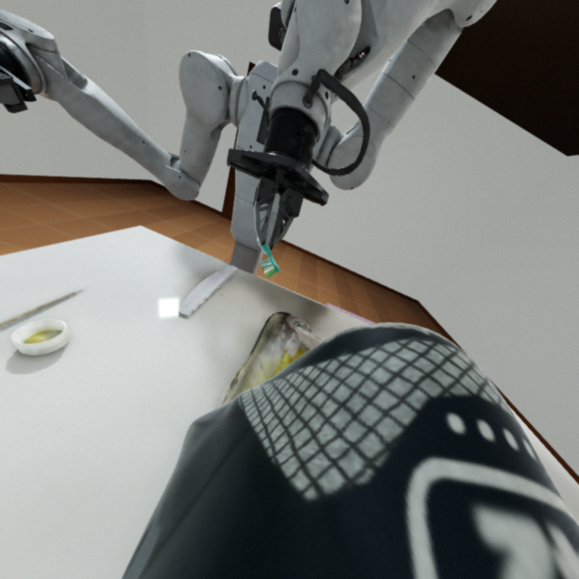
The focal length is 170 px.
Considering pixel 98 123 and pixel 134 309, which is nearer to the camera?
pixel 134 309

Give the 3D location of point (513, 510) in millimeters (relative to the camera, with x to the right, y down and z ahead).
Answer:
(40, 40, 31)

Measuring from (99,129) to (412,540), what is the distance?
77.8cm

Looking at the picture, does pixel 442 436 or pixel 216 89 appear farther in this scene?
pixel 216 89

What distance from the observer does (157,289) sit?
0.920ft

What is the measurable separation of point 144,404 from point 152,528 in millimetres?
135

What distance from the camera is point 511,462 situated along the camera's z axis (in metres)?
0.04

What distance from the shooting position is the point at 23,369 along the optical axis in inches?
6.07

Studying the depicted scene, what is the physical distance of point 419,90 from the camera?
1.157 feet

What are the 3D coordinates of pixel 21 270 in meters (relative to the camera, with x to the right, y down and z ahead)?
(-0.340, -0.024, 0.221)

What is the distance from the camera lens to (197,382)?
7.83 inches

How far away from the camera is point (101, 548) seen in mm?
108

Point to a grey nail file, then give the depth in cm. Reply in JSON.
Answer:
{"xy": [208, 287], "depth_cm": 32.2}

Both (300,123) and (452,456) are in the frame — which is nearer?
(452,456)

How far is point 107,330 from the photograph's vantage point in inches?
8.06

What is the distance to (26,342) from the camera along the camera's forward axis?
0.17m

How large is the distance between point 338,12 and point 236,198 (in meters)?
0.41

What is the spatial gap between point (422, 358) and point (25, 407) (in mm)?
275

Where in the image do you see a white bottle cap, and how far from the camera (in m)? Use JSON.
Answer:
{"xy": [50, 331], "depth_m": 0.182}
